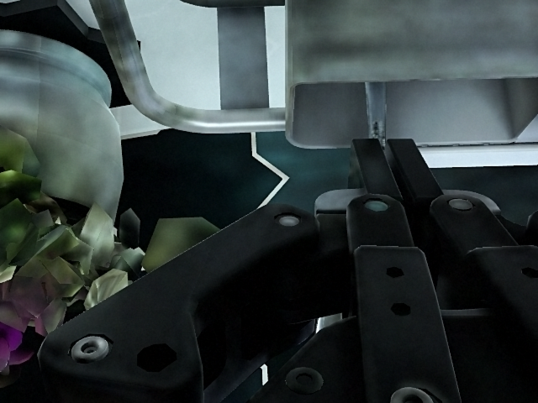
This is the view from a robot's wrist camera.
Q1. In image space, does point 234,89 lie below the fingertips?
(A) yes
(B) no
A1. (B)

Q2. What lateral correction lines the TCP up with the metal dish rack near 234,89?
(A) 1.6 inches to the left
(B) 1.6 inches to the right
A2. (A)

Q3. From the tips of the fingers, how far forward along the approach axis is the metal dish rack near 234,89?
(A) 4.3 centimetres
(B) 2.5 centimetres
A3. (A)

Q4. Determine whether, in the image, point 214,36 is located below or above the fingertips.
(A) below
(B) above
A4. (B)

